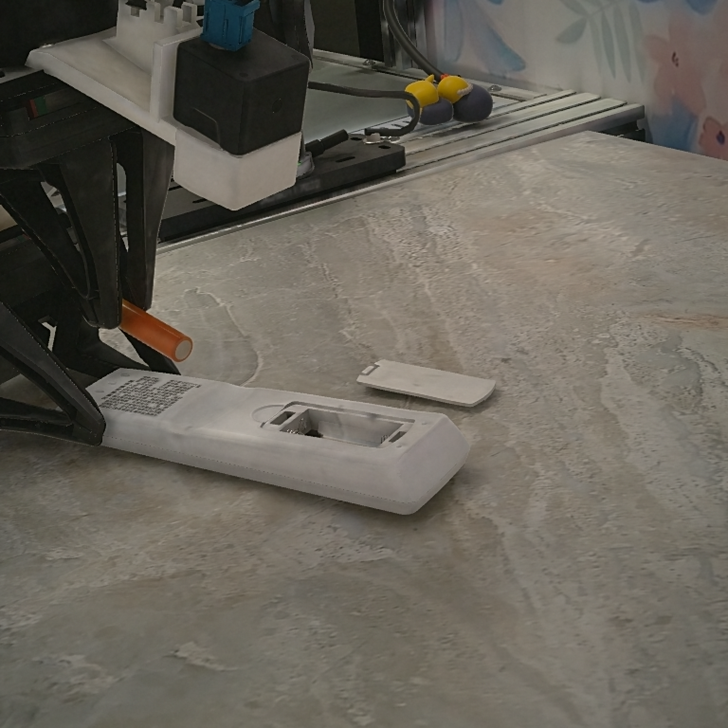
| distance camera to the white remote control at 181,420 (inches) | 21.5 |
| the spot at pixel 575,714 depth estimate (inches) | 15.1 |
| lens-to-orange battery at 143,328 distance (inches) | 19.3 |
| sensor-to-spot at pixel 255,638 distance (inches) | 17.1 |
